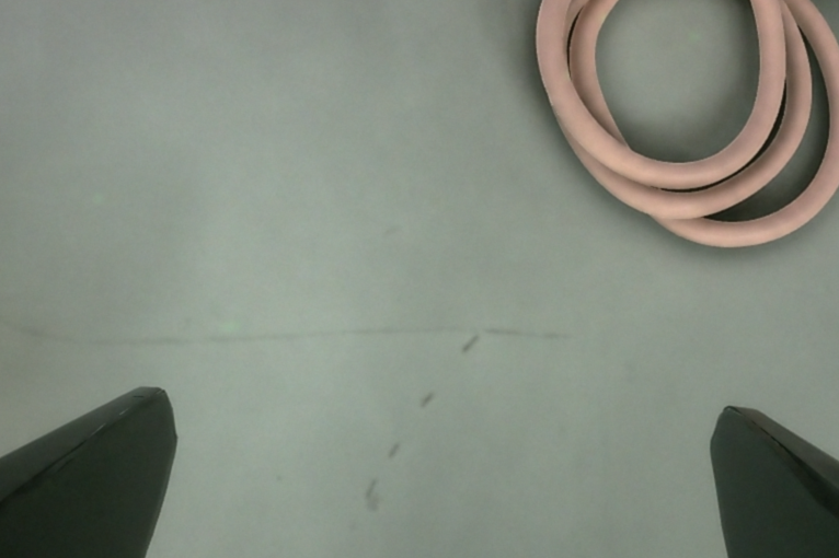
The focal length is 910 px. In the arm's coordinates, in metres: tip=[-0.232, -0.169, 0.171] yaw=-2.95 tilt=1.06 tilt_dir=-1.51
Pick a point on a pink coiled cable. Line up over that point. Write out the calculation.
Pink coiled cable: pixel (780, 53)
Where the gripper would land: (362, 419)
Error right in the picture: about 0.119 m
Error up in the picture: about 0.113 m
Picture right, in the arm's axes = (cos(yaw), sin(yaw)) = (cos(-2.95), sin(-2.95)) = (-0.982, -0.190)
Picture up, in the arm's axes = (-sin(yaw), cos(yaw)) = (0.190, -0.982)
Move = error right * picture right + error up * picture up = 0.119 * (-0.982, -0.190) + 0.113 * (0.190, -0.982) = (-0.095, -0.134) m
Target = tip + move = (-0.232, -0.169) + (-0.095, -0.134) = (-0.327, -0.303) m
Length of the move = sqrt((-0.095)^2 + (-0.134)^2) = 0.164 m
Lined up to begin with (within 0.02 m)? 0.164 >= 0.02, so no
